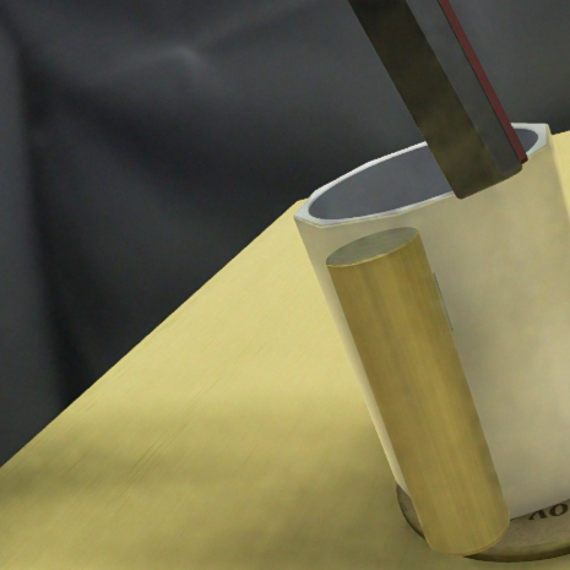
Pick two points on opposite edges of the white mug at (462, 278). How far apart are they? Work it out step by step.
True size ≈ 13.1 cm
Edges: (411, 147), (551, 506)
Size in the image = √((551 − 411)² + (506 − 147)²) = 385 px
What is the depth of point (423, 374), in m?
0.176
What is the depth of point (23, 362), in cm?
94.5
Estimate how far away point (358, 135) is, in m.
0.792
